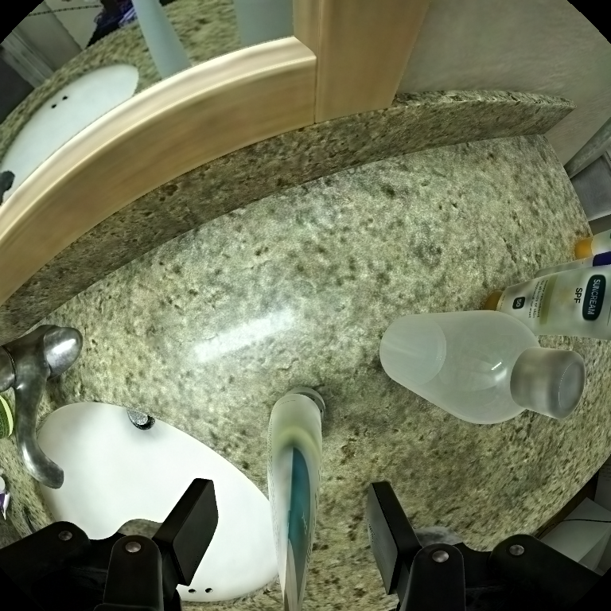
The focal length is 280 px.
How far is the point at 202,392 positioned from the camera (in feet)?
0.732

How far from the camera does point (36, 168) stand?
0.085 meters

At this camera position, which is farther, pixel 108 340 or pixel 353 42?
pixel 108 340

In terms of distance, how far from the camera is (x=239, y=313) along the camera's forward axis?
0.227m

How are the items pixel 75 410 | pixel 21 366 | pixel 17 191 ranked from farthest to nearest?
pixel 75 410, pixel 21 366, pixel 17 191

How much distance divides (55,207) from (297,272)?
18.7cm

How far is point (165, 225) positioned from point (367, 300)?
18.0 cm

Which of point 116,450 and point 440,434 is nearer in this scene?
point 440,434

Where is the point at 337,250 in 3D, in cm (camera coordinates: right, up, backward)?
(2.7, 4.7, -23.0)

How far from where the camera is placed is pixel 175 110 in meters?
0.098

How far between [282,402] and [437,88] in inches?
10.67

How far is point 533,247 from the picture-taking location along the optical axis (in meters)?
0.231

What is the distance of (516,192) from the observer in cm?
23.4

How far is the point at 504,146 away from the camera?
23.8 centimetres

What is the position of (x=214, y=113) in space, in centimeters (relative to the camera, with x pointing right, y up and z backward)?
(-4.6, 9.7, -11.2)

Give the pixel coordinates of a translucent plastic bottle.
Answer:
(432, 346)

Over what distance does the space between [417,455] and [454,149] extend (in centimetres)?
31.4

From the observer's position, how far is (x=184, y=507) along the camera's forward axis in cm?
6.1

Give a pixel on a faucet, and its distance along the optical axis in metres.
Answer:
[37,360], 0.192 metres
